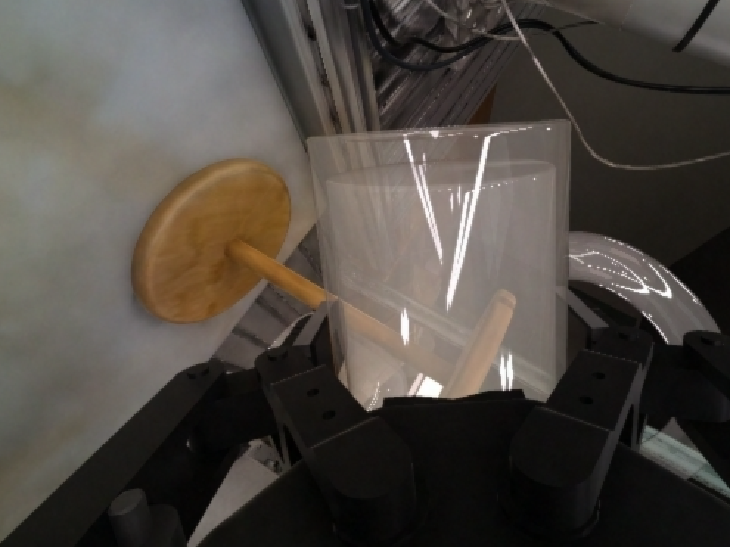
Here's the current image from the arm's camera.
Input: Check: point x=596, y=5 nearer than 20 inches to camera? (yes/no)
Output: Yes
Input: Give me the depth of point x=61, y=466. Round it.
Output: 15 inches
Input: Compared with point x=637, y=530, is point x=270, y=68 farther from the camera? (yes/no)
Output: Yes
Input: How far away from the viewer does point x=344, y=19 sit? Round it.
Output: 10 inches
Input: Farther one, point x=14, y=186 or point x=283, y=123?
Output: Point x=283, y=123
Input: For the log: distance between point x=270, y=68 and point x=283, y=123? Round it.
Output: 2 inches
